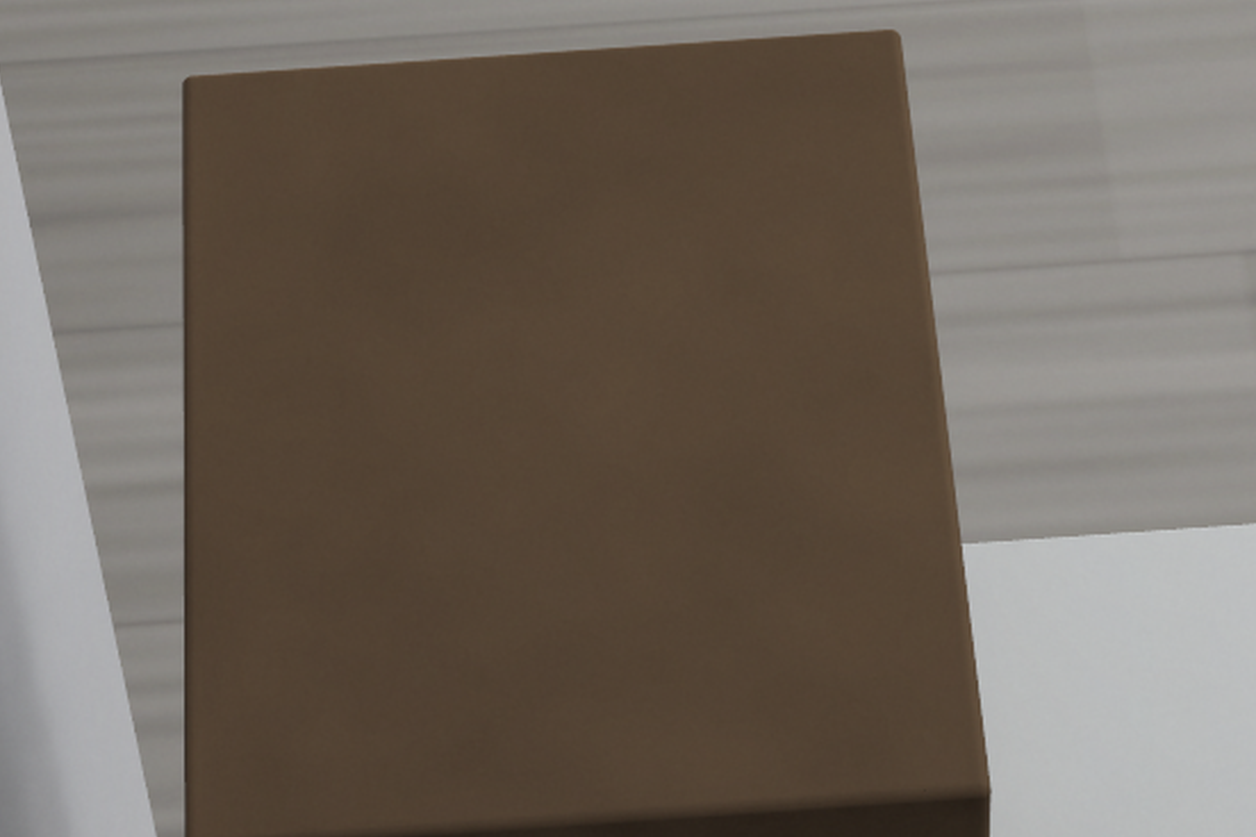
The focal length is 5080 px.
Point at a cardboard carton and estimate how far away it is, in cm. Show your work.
Position in the image: (622, 431)
Edge pixels: (184, 620), (971, 617)
Span in pixels = √((971 − 184)² + (620 − 617)²) = 787 px
Actual span ≈ 20.0 cm
Depth = focal length × actual span ÷ span in pixels = 5080 × 20.0 ÷ 787 = 129.1 cm
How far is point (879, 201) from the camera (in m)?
1.373
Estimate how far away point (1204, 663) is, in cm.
154.8
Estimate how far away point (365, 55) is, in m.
2.723
